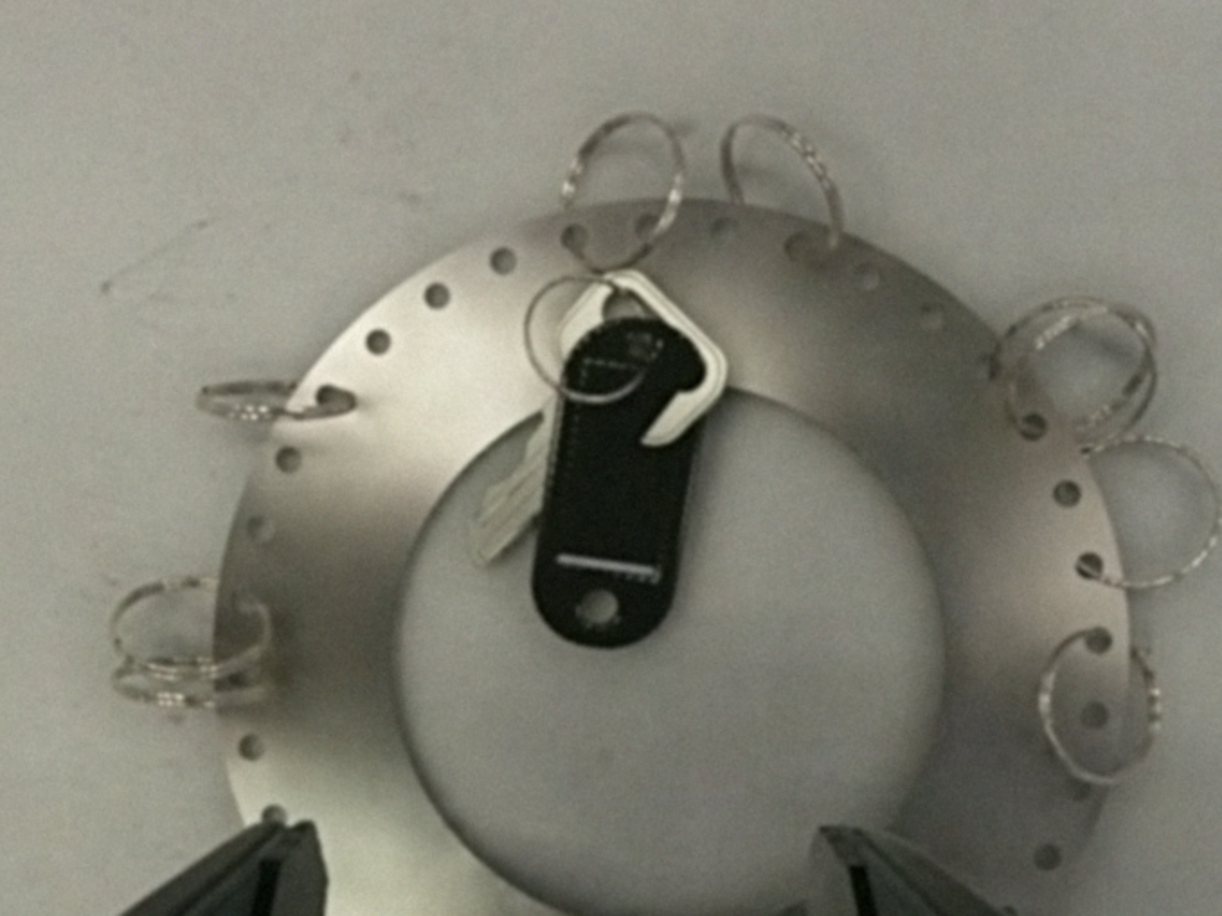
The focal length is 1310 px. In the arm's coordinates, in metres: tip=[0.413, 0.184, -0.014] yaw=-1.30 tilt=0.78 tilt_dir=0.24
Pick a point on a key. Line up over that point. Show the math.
Key: at (645, 445)
Spot straight below the gripper: (558, 735)
Gap right in the picture: about 0.013 m
Gap up in the picture: about 0.044 m
Picture right, in the arm's axes = (cos(yaw), sin(yaw)) = (cos(-1.30), sin(-1.30)) = (0.267, -0.964)
Picture up, in the arm's axes = (-sin(yaw), cos(yaw)) = (0.964, 0.267)
Move = gap right * picture right + gap up * picture up = 0.013 * (0.267, -0.964) + 0.044 * (0.964, 0.267) = (0.046, -0.001) m
New position = tip + move = (0.413, 0.184) + (0.046, -0.001) = (0.459, 0.183) m
Length of the move = sqrt(0.046^2 + (-0.001)^2) = 0.046 m
Lined up before moving (within 0.02 m)? 0.046 >= 0.02, so no
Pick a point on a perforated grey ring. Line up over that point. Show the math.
Perforated grey ring: at (985, 794)
Spot straight below the gripper: (558, 735)
Gap right in the picture: about 0.065 m
Gap up in the picture: about -0.010 m
Picture right, in the arm's axes = (cos(yaw), sin(yaw)) = (cos(-1.30), sin(-1.30)) = (0.267, -0.964)
Picture up, in the arm's axes = (-sin(yaw), cos(yaw)) = (0.964, 0.267)
Move = gap right * picture right + gap up * picture up = 0.065 * (0.267, -0.964) + (-0.010) * (0.964, 0.267) = (0.008, -0.065) m
New position = tip + move = (0.413, 0.184) + (0.008, -0.065) = (0.421, 0.119) m
Length of the move = sqrt(0.008^2 + (-0.065)^2) = 0.065 m
Lined up before moving (within 0.02 m)? 0.065 >= 0.02, so no
